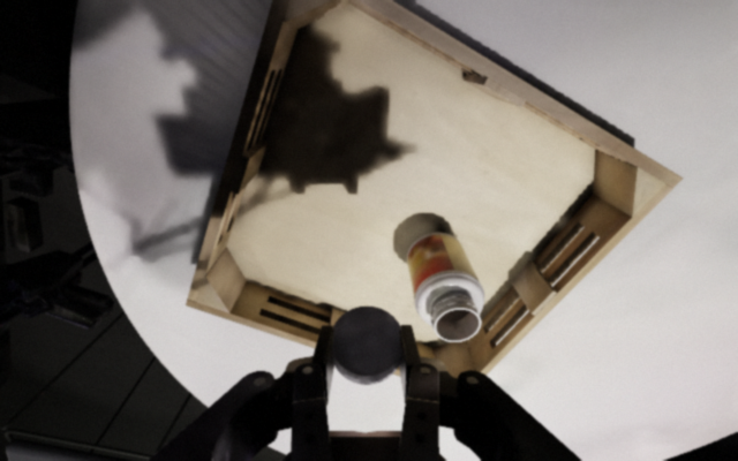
**Question:** How far am I from the bottle near (441,308), measured at the fingertips?
[A] 7.5 cm [B] 11.9 cm [C] 30.6 cm [D] 19.1 cm
**Answer:** [A] 7.5 cm

